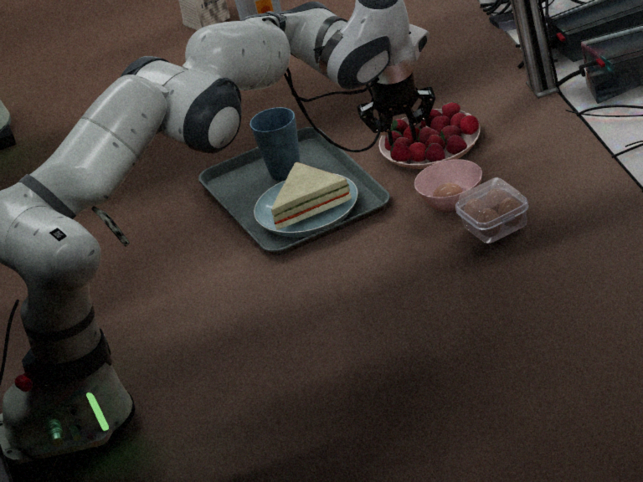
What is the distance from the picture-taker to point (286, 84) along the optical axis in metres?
4.825

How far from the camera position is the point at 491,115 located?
4.576 m

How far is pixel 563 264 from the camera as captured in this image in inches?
162.84

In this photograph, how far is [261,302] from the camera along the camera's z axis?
4227mm

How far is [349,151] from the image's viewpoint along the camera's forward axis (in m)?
4.346

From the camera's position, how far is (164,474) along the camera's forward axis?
12.768 feet

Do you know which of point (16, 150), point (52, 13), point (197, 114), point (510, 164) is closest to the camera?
point (197, 114)

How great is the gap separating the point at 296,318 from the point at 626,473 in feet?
2.386

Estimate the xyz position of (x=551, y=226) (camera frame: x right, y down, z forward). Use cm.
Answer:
(38.5, -2.5, 423.7)

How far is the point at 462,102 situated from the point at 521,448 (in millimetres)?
1039

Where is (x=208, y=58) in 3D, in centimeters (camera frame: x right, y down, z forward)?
(-17.6, -28.4, 394.6)

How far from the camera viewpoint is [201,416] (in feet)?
13.111

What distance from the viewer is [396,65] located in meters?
4.289

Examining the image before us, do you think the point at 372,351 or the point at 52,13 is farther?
the point at 52,13

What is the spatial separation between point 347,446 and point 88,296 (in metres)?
0.459

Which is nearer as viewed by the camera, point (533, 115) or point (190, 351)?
point (190, 351)

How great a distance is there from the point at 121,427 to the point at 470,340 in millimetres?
568

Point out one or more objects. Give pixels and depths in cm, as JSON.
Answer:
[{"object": "blue cup", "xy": [282, 155], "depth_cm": 449.0}, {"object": "clear plastic container", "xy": [480, 209], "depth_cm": 420.1}, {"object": "sandwich", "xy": [307, 196], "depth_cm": 434.9}, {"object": "power supply", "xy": [609, 71], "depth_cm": 455.6}]
